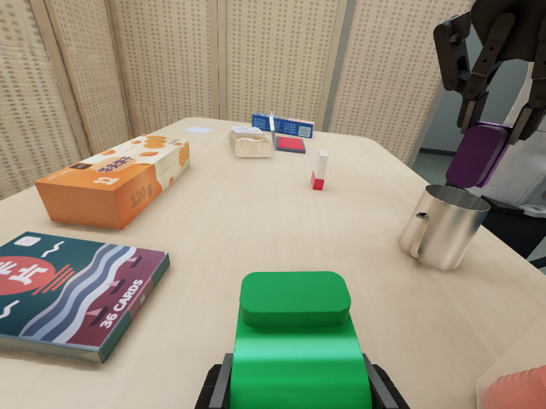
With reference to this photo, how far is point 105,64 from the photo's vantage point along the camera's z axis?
1.013 metres

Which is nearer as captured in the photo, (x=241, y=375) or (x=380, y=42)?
(x=241, y=375)

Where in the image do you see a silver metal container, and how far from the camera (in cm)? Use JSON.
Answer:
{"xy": [447, 224], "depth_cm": 25.8}

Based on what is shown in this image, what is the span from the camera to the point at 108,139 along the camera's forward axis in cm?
101.3

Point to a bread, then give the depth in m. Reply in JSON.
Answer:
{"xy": [257, 146], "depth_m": 0.543}

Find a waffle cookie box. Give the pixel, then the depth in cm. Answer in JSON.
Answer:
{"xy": [148, 169], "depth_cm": 32.1}

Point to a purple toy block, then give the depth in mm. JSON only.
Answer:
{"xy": [463, 170], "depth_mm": 242}

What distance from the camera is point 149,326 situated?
0.186 meters

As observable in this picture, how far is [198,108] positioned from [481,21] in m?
1.208

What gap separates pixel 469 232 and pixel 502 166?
0.327 meters

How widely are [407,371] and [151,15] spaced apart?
1.436 metres

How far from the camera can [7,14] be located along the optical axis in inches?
23.00

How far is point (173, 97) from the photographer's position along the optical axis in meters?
1.197

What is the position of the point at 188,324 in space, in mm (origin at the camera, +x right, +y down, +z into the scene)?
(-68, 96, 190)

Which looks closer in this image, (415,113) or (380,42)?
(380,42)

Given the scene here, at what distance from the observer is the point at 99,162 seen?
31.5cm

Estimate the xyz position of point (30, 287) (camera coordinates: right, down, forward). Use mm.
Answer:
(-188, 65, 184)

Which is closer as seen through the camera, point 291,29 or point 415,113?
point 291,29

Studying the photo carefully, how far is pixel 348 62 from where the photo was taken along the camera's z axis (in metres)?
1.071

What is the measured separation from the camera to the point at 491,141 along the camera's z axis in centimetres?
22.0

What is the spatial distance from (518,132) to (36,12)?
3.400 feet
